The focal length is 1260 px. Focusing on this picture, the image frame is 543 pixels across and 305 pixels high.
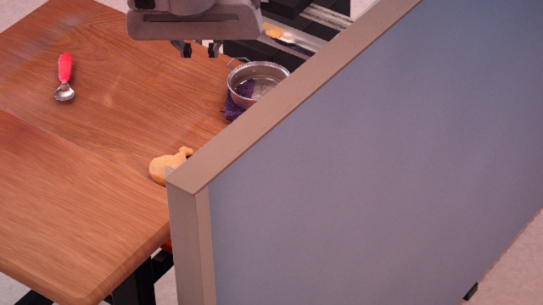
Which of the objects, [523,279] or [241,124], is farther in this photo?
[523,279]

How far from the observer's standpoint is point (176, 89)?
1999 millimetres

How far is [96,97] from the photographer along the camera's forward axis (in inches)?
78.21

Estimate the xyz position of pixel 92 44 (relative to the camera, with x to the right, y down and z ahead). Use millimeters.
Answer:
(-297, -180, 2096)

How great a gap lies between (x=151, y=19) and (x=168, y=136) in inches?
7.13

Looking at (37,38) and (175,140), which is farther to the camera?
(37,38)

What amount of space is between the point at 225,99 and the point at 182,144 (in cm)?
12.5

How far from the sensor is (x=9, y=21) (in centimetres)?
326.4

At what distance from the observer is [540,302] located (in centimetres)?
248.9

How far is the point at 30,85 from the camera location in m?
2.01

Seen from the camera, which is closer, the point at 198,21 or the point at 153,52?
the point at 198,21

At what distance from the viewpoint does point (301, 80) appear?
163.4 cm

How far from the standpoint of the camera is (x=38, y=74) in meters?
2.04

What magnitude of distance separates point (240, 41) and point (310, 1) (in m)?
0.28

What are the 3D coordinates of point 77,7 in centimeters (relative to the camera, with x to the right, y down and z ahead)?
(-33.6, -25.2, 218.1)

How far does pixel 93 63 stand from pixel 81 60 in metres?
0.02

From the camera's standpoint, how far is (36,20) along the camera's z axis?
215.1cm
